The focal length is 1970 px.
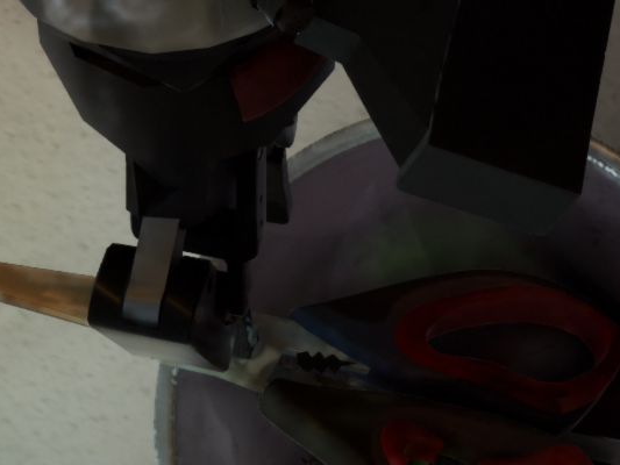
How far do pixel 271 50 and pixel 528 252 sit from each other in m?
0.259

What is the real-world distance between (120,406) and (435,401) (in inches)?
6.05

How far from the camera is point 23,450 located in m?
0.757

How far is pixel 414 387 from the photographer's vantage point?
2.121 feet

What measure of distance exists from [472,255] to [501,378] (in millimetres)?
60

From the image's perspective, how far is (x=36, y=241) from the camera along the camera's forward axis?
77.0 cm

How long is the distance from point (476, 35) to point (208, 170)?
0.294ft

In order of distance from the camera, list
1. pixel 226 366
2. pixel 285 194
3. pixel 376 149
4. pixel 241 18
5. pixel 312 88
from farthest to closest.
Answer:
1. pixel 376 149
2. pixel 285 194
3. pixel 226 366
4. pixel 312 88
5. pixel 241 18

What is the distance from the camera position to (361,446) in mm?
627

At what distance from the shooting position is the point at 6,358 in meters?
0.766

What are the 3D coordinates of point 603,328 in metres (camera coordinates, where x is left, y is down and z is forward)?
(-0.099, 0.032, 0.666)

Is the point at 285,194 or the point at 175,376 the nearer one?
the point at 285,194

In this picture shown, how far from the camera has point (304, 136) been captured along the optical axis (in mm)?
735

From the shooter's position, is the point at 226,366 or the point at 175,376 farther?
the point at 175,376

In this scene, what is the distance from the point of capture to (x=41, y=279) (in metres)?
0.641

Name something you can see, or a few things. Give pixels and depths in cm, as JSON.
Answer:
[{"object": "utensil", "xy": [351, 330], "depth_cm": 64.7}]

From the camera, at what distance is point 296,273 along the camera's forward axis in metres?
0.684

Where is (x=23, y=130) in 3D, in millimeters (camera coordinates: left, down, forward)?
(114, -40, 780)
